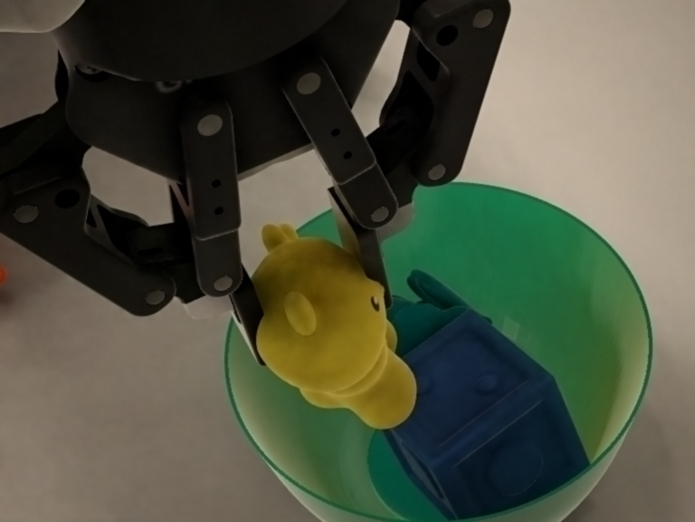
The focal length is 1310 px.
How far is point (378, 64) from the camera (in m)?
0.691
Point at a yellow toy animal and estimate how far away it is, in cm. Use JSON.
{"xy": [315, 285], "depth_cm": 36.1}
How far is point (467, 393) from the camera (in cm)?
46.6
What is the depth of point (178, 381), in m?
0.571
